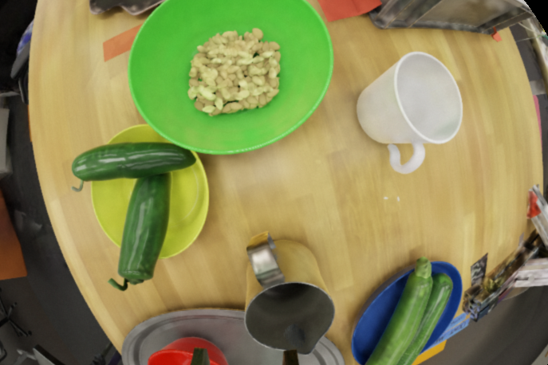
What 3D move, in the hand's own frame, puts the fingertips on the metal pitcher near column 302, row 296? right by 54 millimetres; down by 32 millimetres; forward by 116 millimetres
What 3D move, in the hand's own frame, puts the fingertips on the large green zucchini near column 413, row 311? right by 180 millimetres; down by 46 millimetres; forward by 78 millimetres
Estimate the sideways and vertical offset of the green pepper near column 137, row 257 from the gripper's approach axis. left by 87 millimetres; up by 38 millimetres
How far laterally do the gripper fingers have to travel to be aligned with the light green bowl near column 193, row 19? left by 54 millimetres
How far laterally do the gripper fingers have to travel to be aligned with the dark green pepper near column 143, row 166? left by 85 millimetres
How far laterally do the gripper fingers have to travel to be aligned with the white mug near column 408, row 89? right by 157 millimetres
